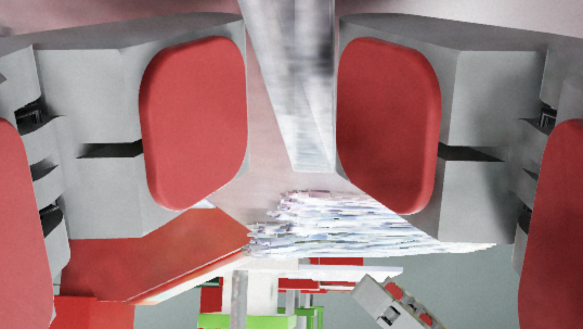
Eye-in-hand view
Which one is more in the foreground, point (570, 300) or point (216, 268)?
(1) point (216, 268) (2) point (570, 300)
2
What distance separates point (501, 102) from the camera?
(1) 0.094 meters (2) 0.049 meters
1
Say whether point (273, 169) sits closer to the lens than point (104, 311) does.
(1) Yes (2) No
1
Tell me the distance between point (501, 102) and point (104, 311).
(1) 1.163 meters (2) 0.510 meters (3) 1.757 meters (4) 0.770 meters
1
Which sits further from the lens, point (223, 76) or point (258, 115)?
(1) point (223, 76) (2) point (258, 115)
2
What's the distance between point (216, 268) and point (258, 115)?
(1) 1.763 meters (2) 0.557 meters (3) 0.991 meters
3
